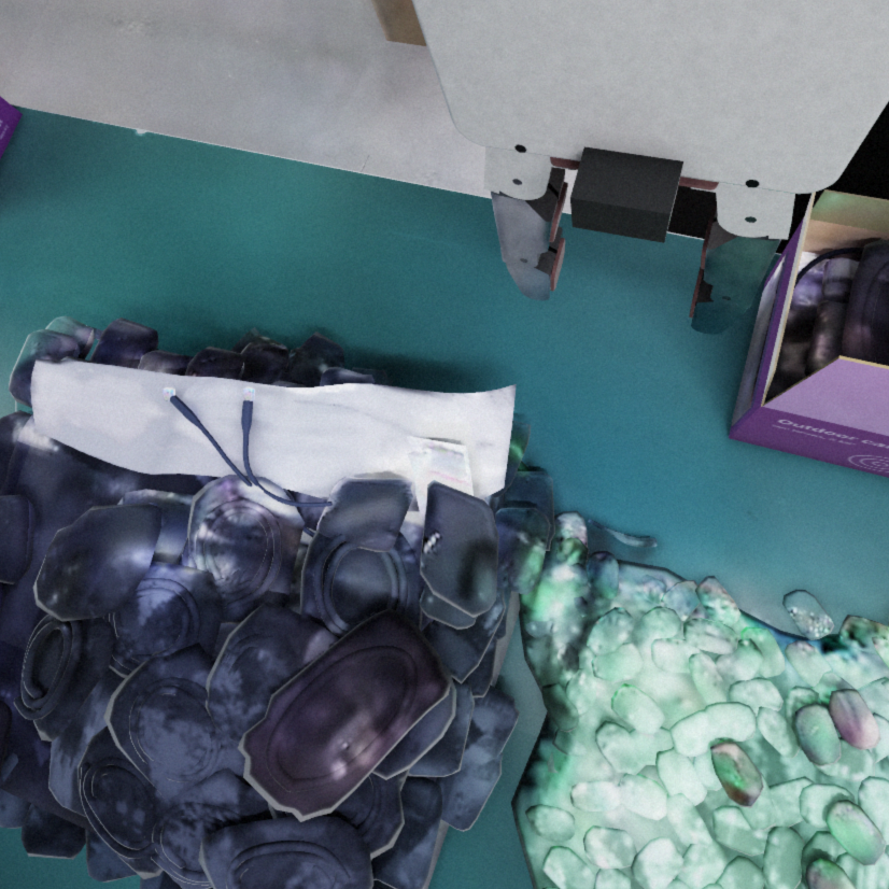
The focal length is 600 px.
In reality, the dark oblong slab @ (384,686) is 8.0 cm wide.
